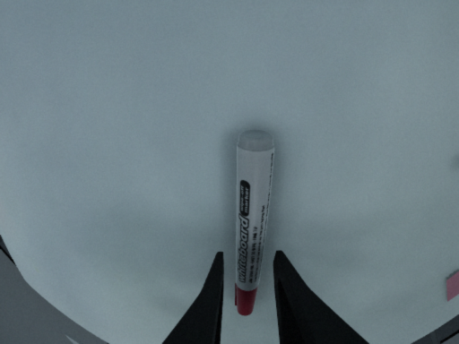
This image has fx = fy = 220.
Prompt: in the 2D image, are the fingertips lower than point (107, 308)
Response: no

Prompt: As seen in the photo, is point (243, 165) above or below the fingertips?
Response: above

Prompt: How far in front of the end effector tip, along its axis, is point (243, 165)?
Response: about 6mm

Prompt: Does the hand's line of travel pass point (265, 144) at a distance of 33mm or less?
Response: no

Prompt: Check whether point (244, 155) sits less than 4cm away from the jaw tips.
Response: no

